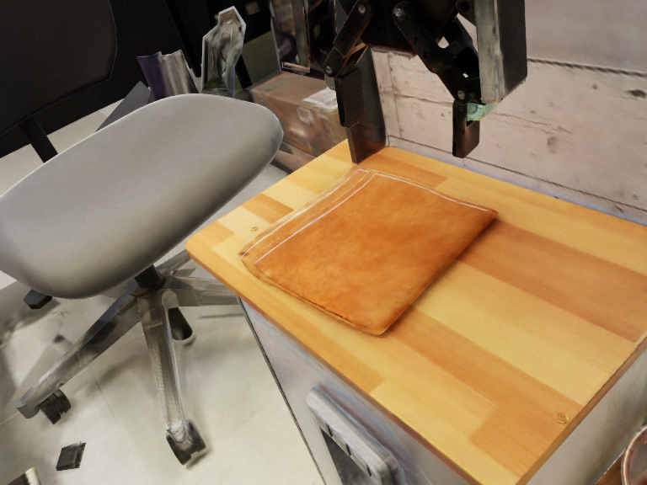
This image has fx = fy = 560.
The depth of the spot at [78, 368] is 121 cm.
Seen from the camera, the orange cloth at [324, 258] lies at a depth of 49 cm.
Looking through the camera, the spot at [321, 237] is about 51 cm away.
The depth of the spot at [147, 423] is 117 cm.
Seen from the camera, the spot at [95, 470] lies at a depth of 111 cm.
